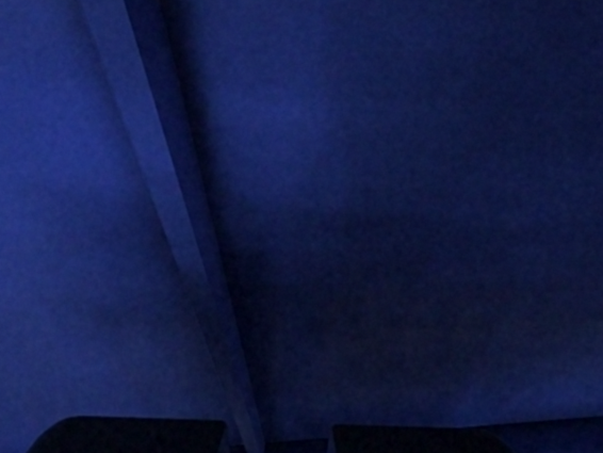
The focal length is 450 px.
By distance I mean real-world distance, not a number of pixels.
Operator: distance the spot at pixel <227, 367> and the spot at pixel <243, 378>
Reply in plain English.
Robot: In the real scene, the spot at pixel <227, 367> and the spot at pixel <243, 378> are separated by 11 mm, point to point.
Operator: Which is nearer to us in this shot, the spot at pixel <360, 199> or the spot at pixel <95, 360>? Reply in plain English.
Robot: Depth-wise, of the spot at pixel <360, 199> and the spot at pixel <95, 360>, the nearer is the spot at pixel <360, 199>.
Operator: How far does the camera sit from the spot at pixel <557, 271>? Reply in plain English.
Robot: Along the camera's viewing axis, the spot at pixel <557, 271> is 75 mm out.
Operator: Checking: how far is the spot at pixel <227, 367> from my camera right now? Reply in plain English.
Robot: The spot at pixel <227, 367> lies at roughly 75 mm from the camera.
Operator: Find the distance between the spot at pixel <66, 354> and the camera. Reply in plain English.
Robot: Measured from the camera, the spot at pixel <66, 354> is 82 mm away.
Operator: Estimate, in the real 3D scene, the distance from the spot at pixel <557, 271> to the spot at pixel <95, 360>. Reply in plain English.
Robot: Measured point to point, the spot at pixel <557, 271> and the spot at pixel <95, 360> are 86 mm apart.
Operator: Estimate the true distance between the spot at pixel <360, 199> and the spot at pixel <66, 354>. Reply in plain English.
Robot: The spot at pixel <360, 199> and the spot at pixel <66, 354> are 63 mm apart.
